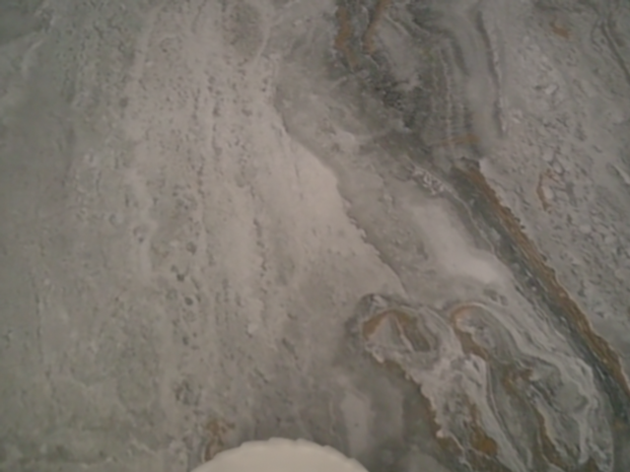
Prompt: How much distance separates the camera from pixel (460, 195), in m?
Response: I'd say 0.210 m.

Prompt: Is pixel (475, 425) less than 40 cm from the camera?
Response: yes

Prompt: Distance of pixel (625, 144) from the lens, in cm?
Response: Around 22.2 cm.

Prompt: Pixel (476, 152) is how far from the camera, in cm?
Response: Pixel (476, 152) sits about 21.7 cm away.

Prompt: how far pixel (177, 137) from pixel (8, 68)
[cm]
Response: 6.8 cm or so.

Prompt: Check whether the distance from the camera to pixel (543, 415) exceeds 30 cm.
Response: no

